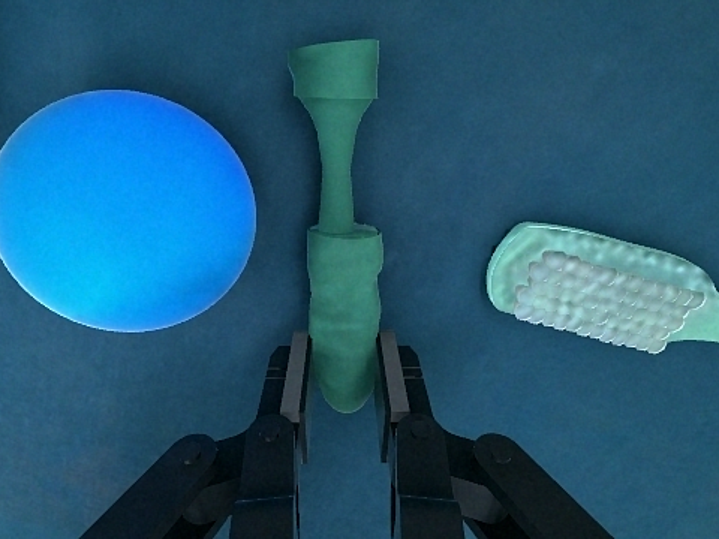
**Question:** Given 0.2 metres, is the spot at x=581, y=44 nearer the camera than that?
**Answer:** Yes.

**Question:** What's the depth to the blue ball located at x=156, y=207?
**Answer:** The depth is 0.082 metres.

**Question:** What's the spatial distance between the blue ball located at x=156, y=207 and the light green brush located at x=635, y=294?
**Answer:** 0.144 metres

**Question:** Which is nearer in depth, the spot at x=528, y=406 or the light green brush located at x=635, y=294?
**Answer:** The light green brush located at x=635, y=294 is nearer.

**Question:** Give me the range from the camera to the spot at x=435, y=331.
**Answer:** The spot at x=435, y=331 sits about 0.161 metres away.

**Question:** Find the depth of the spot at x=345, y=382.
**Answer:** I'd say 0.134 metres.

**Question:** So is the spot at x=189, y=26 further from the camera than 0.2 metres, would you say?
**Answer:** No.

